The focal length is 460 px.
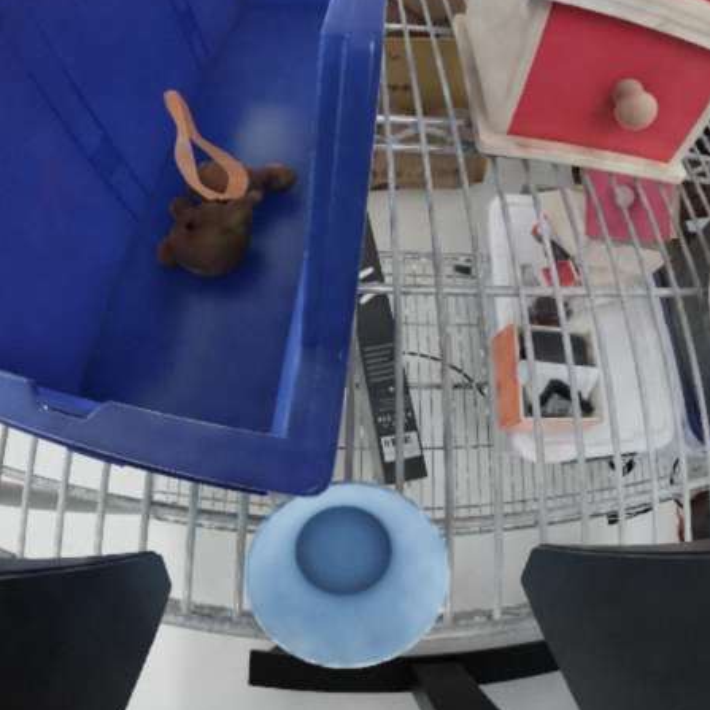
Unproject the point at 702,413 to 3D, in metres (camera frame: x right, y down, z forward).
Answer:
(0.176, 0.040, 0.188)

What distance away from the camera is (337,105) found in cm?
7.5

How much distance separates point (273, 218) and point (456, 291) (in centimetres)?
9.3

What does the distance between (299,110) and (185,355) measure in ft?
0.504

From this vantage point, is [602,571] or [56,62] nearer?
[602,571]

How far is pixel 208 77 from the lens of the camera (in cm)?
24.1

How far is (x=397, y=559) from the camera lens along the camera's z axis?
0.502 ft

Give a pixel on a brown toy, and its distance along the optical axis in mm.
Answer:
(219, 239), 176 mm

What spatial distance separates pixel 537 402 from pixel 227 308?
140 mm

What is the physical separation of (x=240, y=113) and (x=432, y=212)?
126 millimetres

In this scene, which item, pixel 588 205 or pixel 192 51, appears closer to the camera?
pixel 192 51

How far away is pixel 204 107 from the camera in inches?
9.11

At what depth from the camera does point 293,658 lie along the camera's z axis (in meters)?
0.678

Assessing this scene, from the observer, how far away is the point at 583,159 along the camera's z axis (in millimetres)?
225

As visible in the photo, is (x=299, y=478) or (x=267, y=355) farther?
(x=267, y=355)

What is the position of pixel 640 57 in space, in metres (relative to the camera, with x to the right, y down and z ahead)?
(0.146, -0.136, 0.159)

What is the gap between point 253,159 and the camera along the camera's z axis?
0.219 m

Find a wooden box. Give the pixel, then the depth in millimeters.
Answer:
(571, 107), 198 millimeters

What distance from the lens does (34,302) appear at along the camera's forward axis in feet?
0.470

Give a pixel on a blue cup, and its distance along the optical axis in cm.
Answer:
[342,551], 16.3 cm
